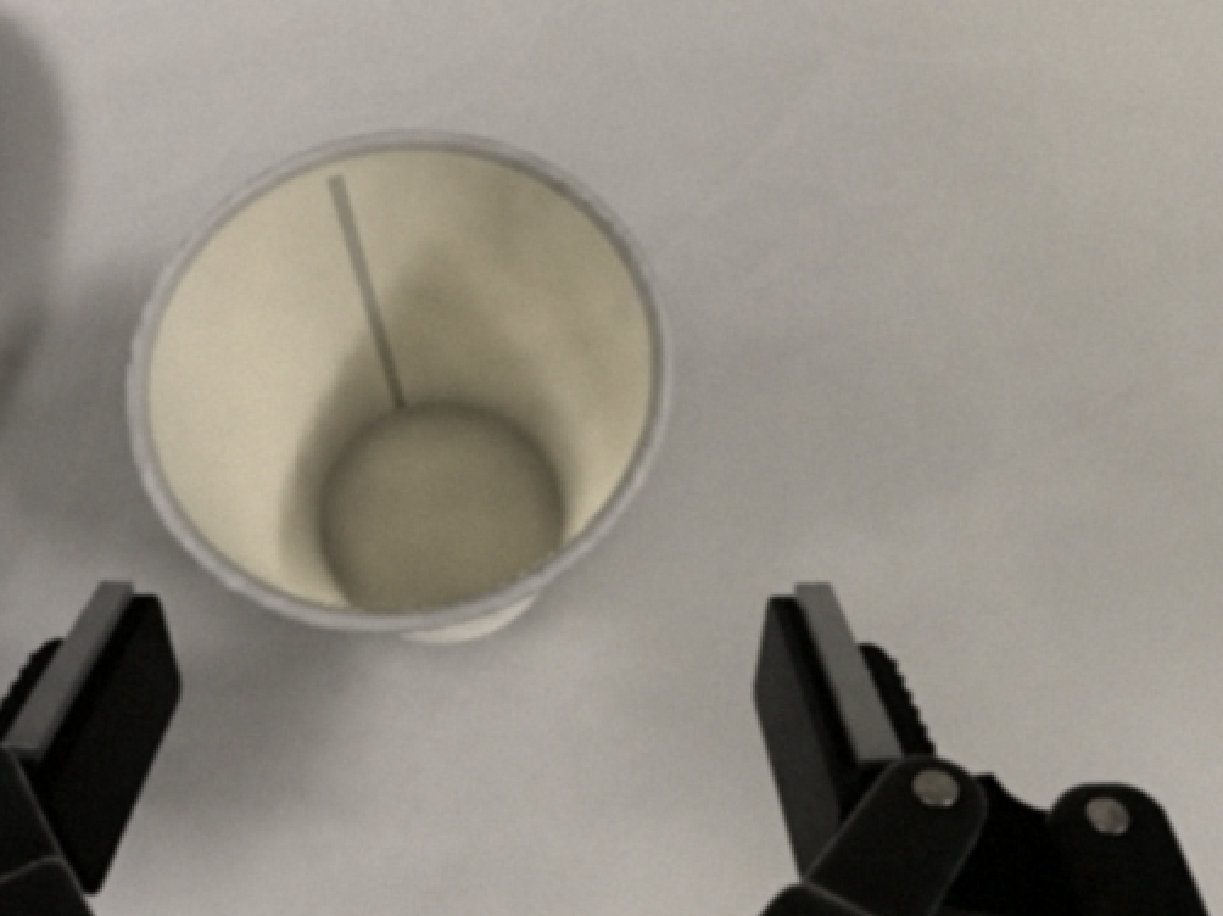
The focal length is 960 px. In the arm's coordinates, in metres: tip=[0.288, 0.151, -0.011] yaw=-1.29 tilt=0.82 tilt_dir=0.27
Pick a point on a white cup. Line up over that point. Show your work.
White cup: pixel (505, 408)
Going straight down, the gripper lands at: (477, 623)
Gap right in the image: about 0.004 m
Gap up in the image: about 0.053 m
Image right, in the arm's axes = (cos(yaw), sin(yaw)) = (cos(-1.29), sin(-1.29)) = (0.277, -0.961)
Image up, in the arm's axes = (-sin(yaw), cos(yaw)) = (0.961, 0.277)
Move = gap right * image right + gap up * image up = 0.004 * (0.277, -0.961) + 0.053 * (0.961, 0.277) = (0.052, 0.011) m
New position = tip + move = (0.288, 0.151) + (0.052, 0.011) = (0.340, 0.162) m
Distance to move = sqrt(0.052^2 + 0.011^2) = 0.053 m
Lined up before moving (within 0.02 m)? 0.053 >= 0.02, so no
